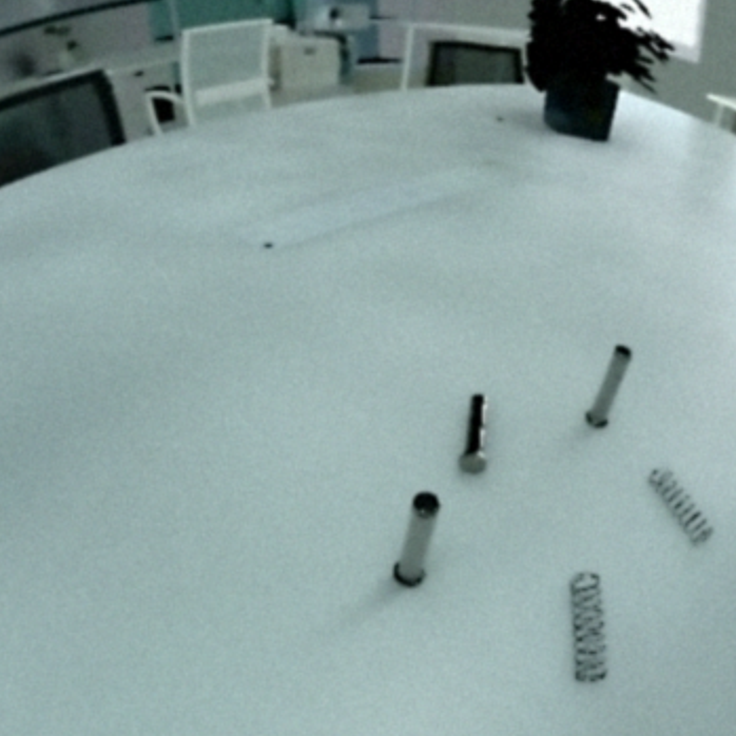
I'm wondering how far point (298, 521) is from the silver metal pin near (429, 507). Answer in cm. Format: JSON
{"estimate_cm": 8.8}

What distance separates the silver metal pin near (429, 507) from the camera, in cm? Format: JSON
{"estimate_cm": 21.8}

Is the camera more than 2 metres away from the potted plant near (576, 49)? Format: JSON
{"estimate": false}

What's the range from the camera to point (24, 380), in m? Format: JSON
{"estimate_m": 0.358}

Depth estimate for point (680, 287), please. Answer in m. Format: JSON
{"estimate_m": 0.524}

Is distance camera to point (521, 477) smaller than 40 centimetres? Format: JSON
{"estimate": true}

